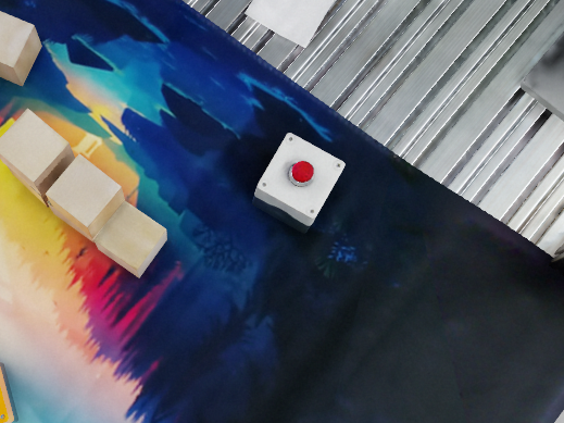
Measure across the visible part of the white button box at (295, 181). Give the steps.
Physical size ≈ 7.2 cm
Opposite edges: (268, 166), (325, 199)
Size in the image = √((325 − 268)² + (199 − 166)²) = 66 px
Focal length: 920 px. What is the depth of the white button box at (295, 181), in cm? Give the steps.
Distance from the camera = focal length × physical size / size in the image = 920 × 7.2 / 66 = 100.4 cm
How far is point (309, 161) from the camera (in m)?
1.009
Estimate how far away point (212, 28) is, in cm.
112.3
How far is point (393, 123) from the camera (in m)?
1.102
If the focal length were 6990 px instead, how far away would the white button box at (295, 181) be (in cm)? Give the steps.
Distance from the camera = focal length × physical size / size in the image = 6990 × 7.2 / 66 = 762.5 cm
